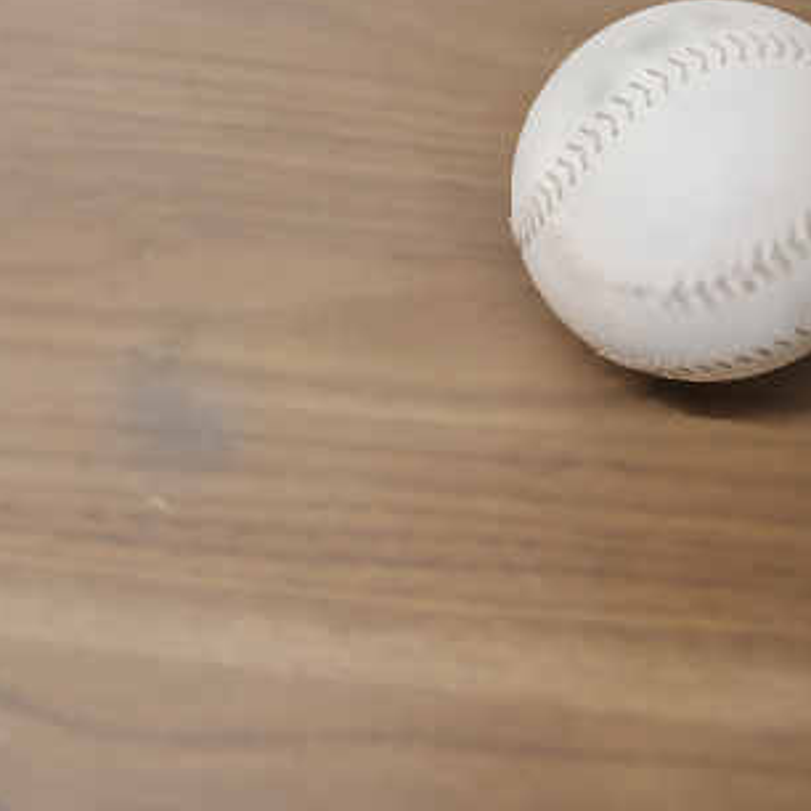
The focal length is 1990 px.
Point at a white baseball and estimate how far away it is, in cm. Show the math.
Location: (682, 144)
Endpoints: (707, 0), (707, 380)
Size in pixels = 380 − 0 = 380 px
True size ≈ 7.1 cm
Depth = focal length × true size / size in pixels = 1990 × 7.1 / 380 = 37.2 cm
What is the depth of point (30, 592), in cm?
38.6
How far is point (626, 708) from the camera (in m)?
0.377
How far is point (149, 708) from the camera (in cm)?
37.5
